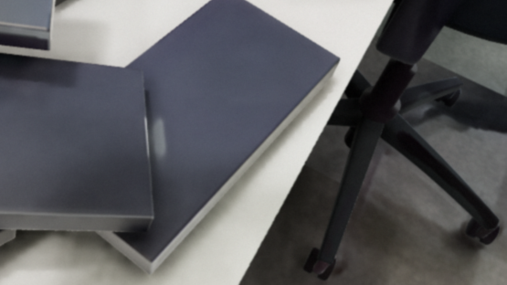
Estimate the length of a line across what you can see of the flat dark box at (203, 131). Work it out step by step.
True size ≈ 9.6 cm
Endpoints: (129, 63), (245, 170)
Size in the image = √((245 − 129)² + (170 − 63)²) = 158 px
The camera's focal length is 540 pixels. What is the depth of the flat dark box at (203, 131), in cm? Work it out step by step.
Distance from the camera = focal length × true size / size in the image = 540 × 9.6 / 158 = 32.8 cm
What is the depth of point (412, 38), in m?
0.677
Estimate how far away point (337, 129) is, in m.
1.275
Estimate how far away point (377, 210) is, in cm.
117.4
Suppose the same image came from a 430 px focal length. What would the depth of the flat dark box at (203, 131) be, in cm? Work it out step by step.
Distance from the camera = focal length × true size / size in the image = 430 × 9.6 / 158 = 26.1 cm
